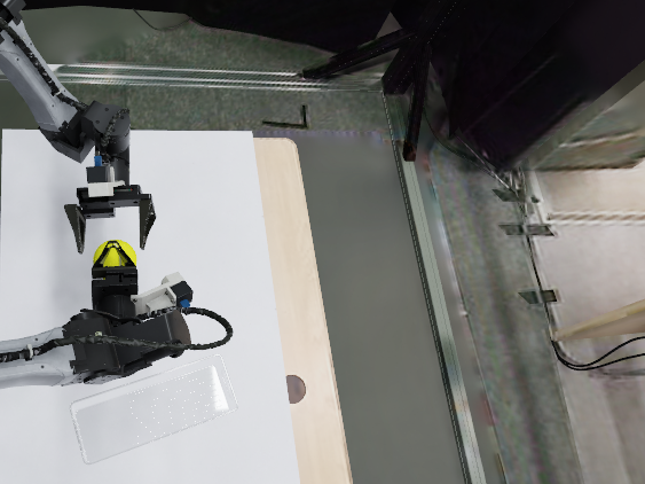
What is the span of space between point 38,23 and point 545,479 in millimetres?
2251

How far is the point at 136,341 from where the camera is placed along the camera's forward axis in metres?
0.701

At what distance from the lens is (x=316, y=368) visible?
1187mm

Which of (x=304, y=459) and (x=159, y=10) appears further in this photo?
(x=159, y=10)

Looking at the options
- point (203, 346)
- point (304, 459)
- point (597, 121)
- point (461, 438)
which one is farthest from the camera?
point (597, 121)

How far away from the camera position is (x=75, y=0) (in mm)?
2073

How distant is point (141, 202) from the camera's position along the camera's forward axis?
950 mm

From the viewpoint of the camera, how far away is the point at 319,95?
7.425 feet

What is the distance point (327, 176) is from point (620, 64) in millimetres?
949

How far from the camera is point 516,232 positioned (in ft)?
7.485

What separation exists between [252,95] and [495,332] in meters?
1.185

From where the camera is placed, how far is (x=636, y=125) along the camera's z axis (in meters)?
2.222

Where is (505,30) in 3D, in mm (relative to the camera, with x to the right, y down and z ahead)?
(606, -701, 2057)

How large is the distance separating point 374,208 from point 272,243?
37.20 inches

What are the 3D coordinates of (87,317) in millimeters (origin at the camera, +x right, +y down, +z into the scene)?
(-298, 95, 753)

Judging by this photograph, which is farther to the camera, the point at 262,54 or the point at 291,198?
the point at 262,54

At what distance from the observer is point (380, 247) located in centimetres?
210.0
